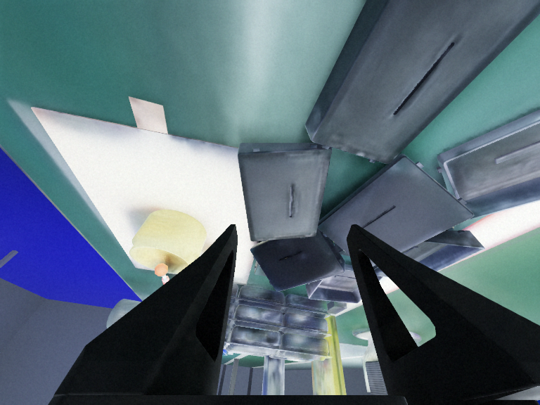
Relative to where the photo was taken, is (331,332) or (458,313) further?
(331,332)

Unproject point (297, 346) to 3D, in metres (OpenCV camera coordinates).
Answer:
(0.040, 0.211, 0.267)

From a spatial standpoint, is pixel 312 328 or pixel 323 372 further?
pixel 323 372

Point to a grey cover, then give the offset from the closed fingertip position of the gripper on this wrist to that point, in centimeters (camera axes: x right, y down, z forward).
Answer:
(279, 170), offset (-0.8, -3.8, -0.2)

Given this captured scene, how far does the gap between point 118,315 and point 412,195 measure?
1.727 ft

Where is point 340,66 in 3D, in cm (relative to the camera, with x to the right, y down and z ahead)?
(3.1, -6.0, 8.0)

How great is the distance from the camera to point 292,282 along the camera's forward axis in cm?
18.5

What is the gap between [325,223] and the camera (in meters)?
0.15

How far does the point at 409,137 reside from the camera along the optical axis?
99 millimetres

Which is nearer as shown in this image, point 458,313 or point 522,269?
point 458,313

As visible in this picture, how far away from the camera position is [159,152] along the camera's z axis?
0.13m

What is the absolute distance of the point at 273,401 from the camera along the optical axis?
34 millimetres

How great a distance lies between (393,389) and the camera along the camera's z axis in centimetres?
7.7

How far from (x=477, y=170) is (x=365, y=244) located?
96mm

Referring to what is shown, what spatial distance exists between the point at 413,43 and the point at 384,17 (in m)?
0.02

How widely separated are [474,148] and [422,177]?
2.8 centimetres

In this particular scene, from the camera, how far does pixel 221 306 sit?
3.55 inches

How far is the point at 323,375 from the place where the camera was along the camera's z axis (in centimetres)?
31.7
